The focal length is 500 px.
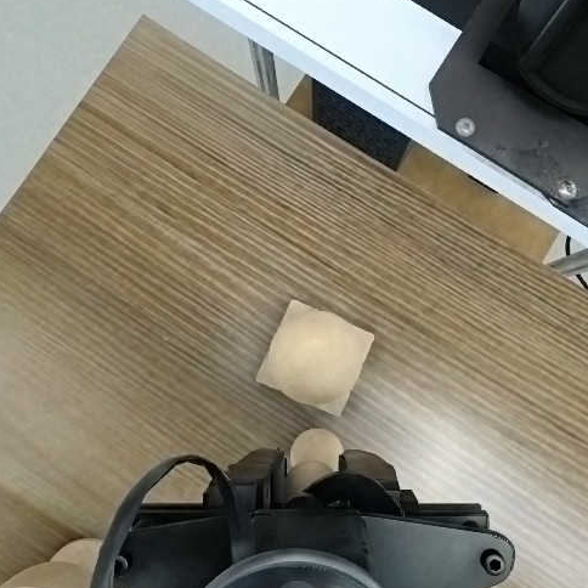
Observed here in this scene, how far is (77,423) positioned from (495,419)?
207mm

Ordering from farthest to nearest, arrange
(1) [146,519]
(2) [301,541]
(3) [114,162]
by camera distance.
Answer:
(3) [114,162], (1) [146,519], (2) [301,541]

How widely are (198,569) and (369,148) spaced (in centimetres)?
72.0

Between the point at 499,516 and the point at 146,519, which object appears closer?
the point at 146,519

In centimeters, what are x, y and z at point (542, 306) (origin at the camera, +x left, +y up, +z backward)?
(-12.8, -0.7, -24.9)

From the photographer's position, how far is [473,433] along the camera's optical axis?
24.3 cm

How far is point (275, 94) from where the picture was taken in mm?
726

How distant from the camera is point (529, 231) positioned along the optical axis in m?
0.803

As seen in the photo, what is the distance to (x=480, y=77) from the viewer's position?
0.272 metres

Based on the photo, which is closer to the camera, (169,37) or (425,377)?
(425,377)

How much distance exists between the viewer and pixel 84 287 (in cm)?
26.1

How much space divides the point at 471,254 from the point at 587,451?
0.374 feet

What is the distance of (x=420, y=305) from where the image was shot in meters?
0.252

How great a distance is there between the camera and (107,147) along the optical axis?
26.9 cm

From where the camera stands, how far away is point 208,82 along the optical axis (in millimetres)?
271

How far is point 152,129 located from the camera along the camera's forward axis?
26.9cm

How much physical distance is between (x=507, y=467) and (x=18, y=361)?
24.8 centimetres

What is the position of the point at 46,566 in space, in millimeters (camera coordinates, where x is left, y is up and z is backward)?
(99, -110, -206)

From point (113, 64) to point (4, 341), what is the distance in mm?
154

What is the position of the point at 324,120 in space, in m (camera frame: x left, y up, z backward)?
(-0.049, 0.264, -0.768)

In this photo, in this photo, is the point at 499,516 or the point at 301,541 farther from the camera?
the point at 499,516

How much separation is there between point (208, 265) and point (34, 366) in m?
0.099

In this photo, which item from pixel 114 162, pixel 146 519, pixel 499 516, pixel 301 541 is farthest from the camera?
pixel 114 162
